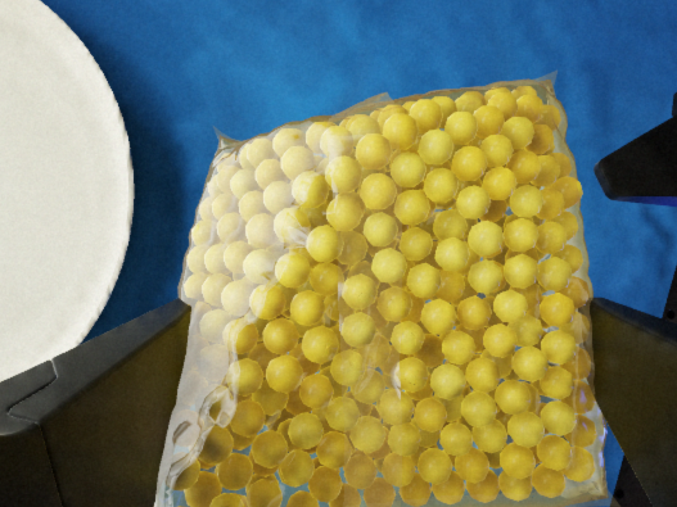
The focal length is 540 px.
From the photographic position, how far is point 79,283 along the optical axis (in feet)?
0.767

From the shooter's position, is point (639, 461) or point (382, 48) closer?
point (639, 461)

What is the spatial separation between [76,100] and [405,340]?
210 millimetres

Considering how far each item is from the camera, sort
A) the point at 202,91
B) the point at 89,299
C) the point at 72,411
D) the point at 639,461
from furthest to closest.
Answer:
the point at 202,91, the point at 89,299, the point at 639,461, the point at 72,411

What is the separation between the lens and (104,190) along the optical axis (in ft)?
0.780

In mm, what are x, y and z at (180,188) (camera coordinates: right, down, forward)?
(-71, -30, 245)

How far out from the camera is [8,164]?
23.7 centimetres

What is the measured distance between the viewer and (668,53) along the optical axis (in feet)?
0.878

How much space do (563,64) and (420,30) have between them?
7.1cm

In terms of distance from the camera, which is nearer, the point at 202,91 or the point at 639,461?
the point at 639,461

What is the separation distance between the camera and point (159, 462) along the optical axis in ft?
0.285

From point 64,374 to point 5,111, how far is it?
217 mm

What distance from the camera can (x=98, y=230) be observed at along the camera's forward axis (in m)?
0.236

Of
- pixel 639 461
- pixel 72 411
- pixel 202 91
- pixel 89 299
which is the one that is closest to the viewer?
pixel 72 411

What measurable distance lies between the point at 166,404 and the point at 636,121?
0.265 m

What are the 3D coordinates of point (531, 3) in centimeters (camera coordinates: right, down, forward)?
(9.3, -12.1, 26.2)

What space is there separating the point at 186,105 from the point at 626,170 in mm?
186

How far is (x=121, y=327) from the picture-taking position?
88 mm

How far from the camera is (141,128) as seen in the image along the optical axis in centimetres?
24.7

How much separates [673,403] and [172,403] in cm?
8.0

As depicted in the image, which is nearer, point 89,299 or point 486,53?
point 89,299

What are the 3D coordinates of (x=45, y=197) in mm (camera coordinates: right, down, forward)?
(-128, -25, 237)

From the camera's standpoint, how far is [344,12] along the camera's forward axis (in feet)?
0.850
